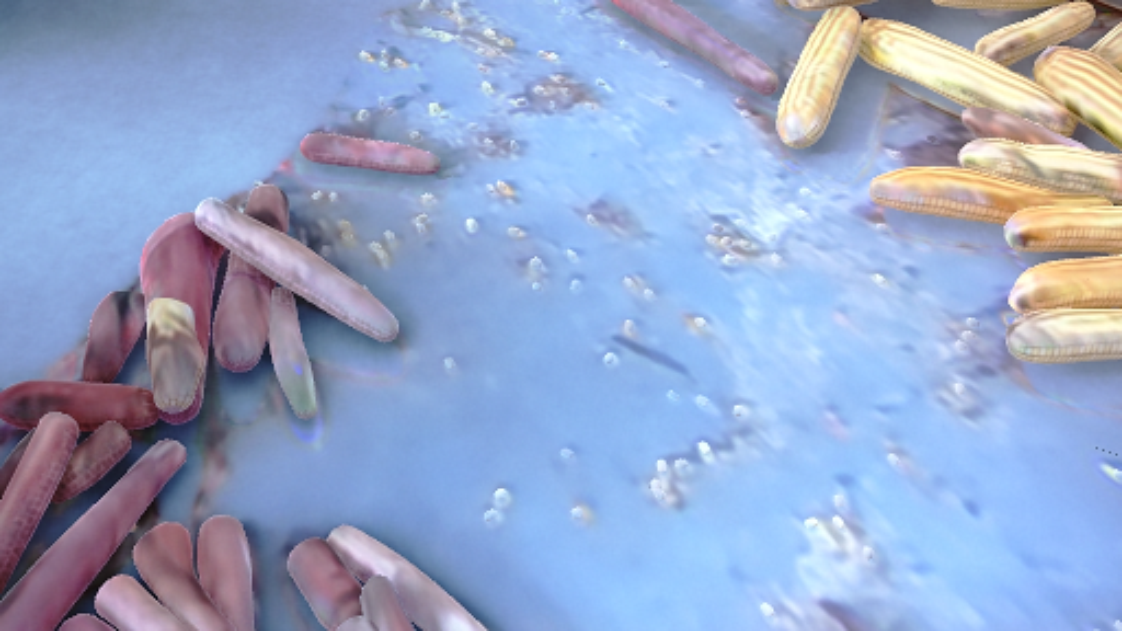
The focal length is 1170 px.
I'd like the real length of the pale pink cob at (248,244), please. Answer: 16.9 cm.
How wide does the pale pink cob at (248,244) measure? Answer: 3.2 cm.
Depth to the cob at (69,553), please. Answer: 71.5 cm.
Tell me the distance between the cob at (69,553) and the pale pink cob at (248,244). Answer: 24.5 cm.
